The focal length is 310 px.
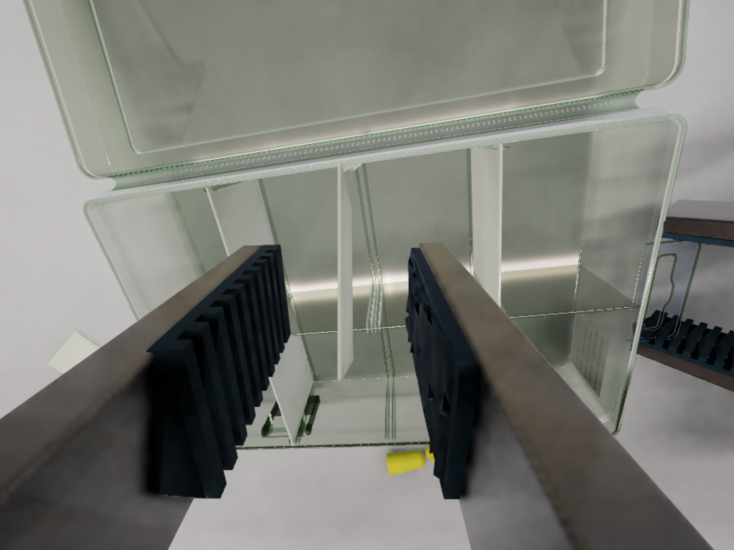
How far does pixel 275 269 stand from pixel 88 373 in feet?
0.132

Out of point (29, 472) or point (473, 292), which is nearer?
point (29, 472)

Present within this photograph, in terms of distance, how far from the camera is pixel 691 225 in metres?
0.101

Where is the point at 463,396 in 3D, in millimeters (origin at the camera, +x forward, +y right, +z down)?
(34, 10, 13)

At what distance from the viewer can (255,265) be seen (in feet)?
0.200

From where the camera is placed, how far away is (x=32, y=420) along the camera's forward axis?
0.087ft

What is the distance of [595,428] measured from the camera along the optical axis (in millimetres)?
25

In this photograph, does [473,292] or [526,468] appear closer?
[526,468]

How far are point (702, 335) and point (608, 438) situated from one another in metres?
0.152

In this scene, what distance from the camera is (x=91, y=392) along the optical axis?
29 millimetres

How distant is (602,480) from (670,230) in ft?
0.411

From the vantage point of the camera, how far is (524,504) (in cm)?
2.4

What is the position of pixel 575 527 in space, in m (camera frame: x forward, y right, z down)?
(0.019, 0.012, 0.015)

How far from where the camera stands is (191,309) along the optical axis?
0.142ft

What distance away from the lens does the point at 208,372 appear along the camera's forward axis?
4.1 cm

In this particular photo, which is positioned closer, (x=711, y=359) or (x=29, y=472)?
(x=29, y=472)
